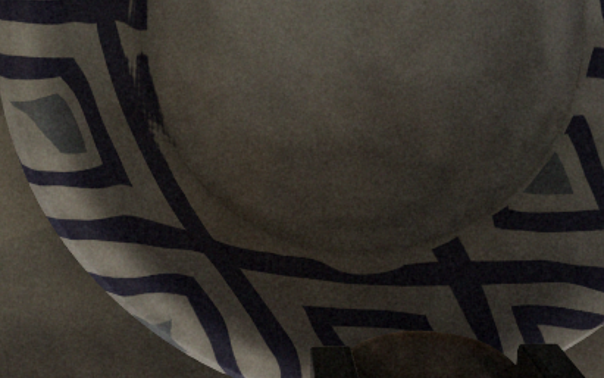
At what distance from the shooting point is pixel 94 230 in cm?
18.6

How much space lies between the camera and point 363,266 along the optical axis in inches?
8.66

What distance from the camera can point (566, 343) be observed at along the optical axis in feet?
0.658

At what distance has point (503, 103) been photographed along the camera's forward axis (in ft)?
0.729

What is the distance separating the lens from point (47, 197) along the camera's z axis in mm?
184

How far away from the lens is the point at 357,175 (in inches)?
8.80

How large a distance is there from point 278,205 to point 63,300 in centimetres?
5.7

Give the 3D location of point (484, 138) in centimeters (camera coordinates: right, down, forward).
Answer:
(4.3, -1.2, 22.4)

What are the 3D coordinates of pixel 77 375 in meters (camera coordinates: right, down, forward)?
(-0.055, 0.046, 0.232)

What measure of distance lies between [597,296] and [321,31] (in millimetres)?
84

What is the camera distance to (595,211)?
0.205m

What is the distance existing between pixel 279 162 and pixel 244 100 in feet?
0.055

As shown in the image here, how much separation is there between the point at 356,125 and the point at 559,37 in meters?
0.051

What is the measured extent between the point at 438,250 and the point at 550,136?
0.038 m

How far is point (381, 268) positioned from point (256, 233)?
30mm

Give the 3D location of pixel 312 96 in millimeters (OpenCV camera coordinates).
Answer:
(2, -21, 218)

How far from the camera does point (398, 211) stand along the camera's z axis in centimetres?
22.6

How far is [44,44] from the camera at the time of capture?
0.177 m
